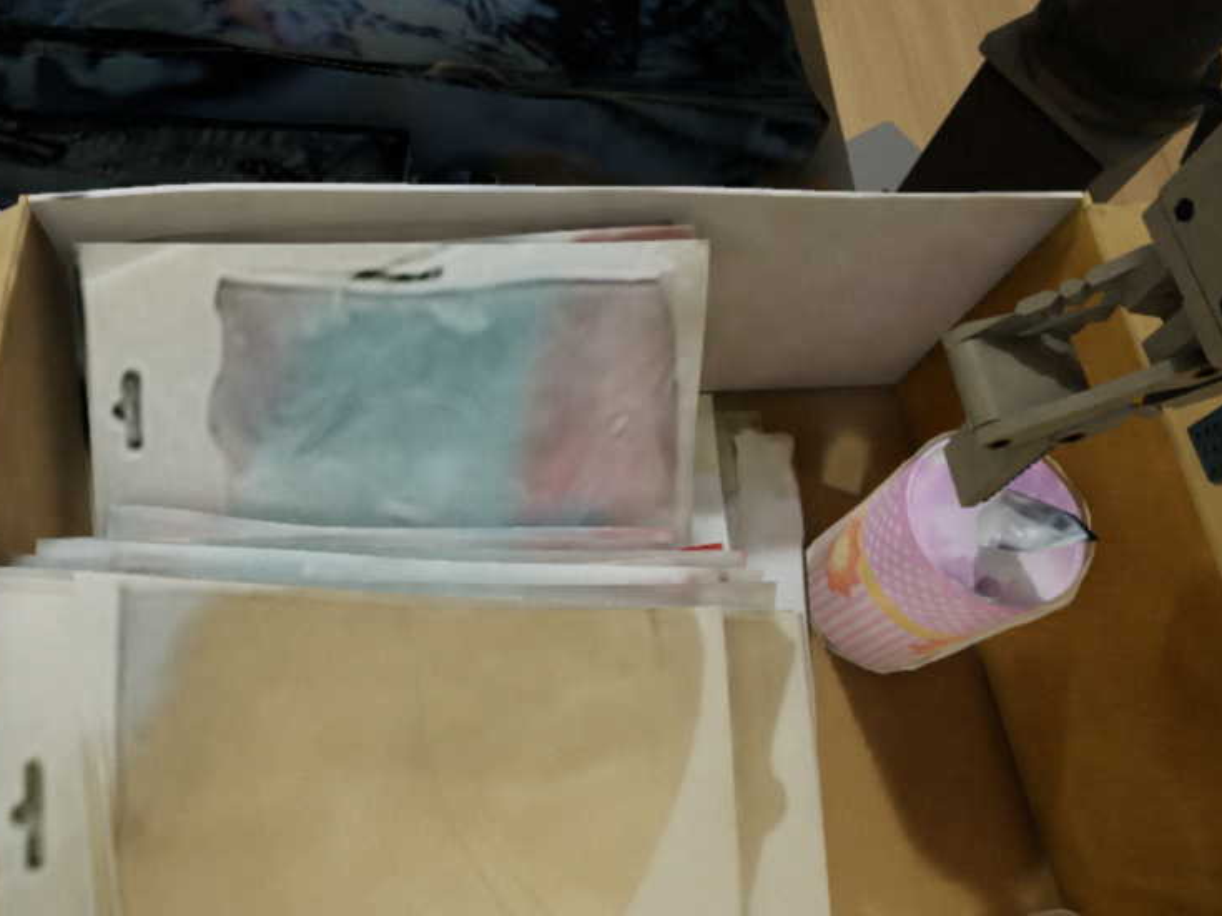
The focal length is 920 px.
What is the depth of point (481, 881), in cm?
26.5
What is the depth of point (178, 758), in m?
0.26
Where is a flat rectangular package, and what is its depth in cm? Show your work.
Pixel: (562, 768)
Edge pixels: (435, 765), (732, 760)
Span in the image = √((732 - 435)² + (765 - 760)²) = 297 px
Actual span ≈ 8.8 cm
Distance from the camera = focal length · actual span / span in the image = 920 · 8.8 / 297 = 27.3 cm
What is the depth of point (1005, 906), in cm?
38.4
